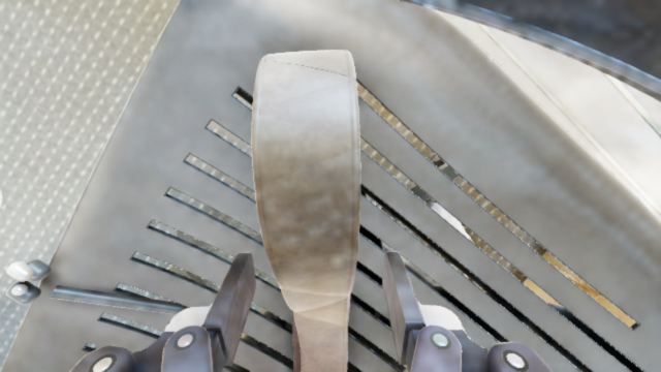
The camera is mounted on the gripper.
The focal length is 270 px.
(1) How far is the belt seen at [292, 117] from the spot at [318, 202]? (in cm) Answer in JSON.
Solution: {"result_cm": 3.0}
(2) How far from the camera would you say the belt seen at [292, 117] is? (in cm) Answer in JSON.
Solution: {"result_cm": 9.2}
(3) camera to the spot at [306, 192] distance pls
(in cm) Answer in JSON.
Solution: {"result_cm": 9.4}
(4) Guess how far the spot at [638, 313] is from the lens. (in cm) Answer in JSON.
Solution: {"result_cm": 21.3}
